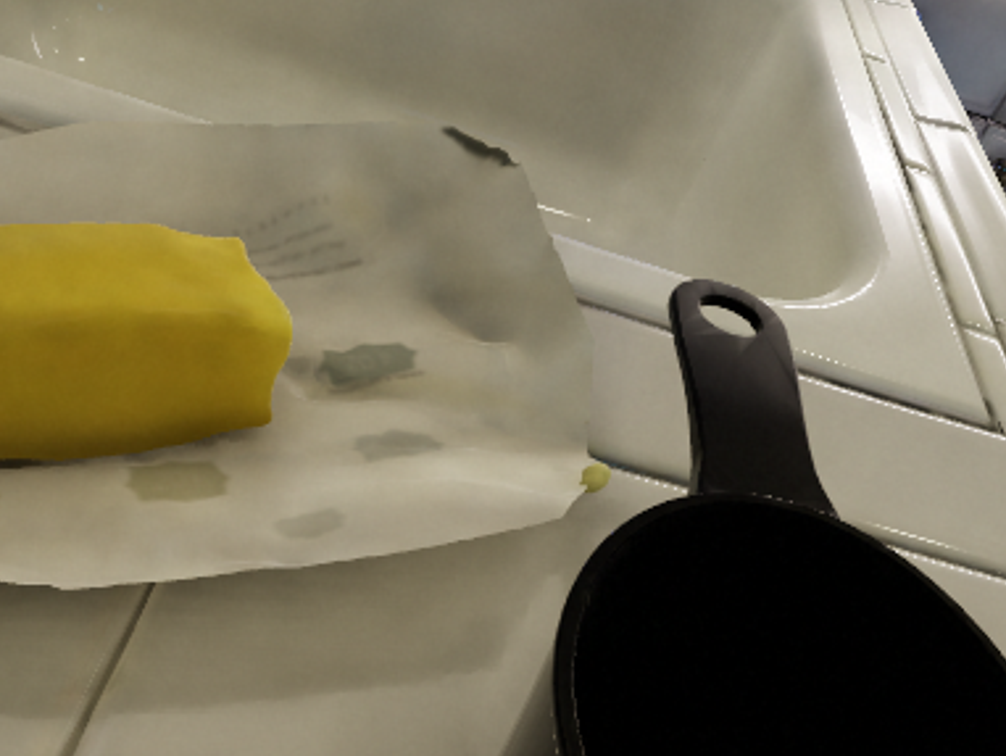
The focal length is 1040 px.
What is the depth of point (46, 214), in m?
0.239
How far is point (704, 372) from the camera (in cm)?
18.9
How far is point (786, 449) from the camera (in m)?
0.179
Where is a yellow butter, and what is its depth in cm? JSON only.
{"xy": [75, 320], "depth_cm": 18.5}
